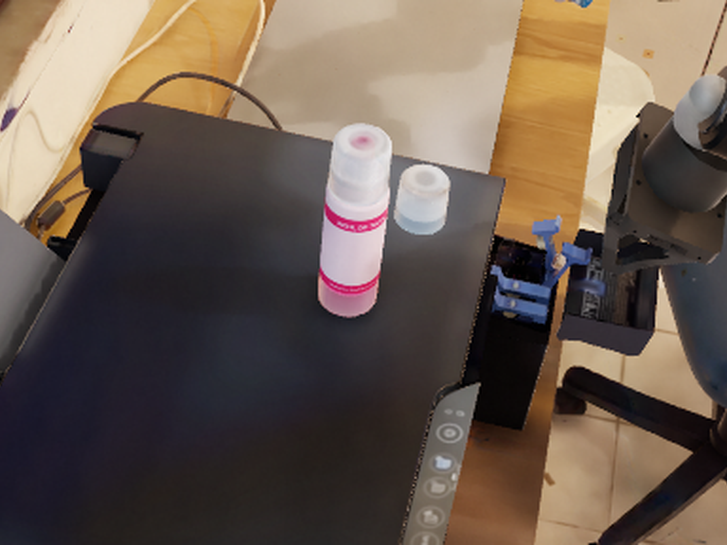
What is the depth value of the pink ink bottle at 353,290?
Maybe 80.8 cm.
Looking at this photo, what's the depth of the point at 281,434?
Looks like 76.3 cm.
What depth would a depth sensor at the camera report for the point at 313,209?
The camera is 89.2 cm from the point at 313,209.
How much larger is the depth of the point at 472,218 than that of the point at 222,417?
It's 13.0 cm deeper.
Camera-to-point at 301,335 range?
I'd estimate 81.5 cm.
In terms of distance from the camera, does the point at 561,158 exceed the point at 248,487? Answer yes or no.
Yes
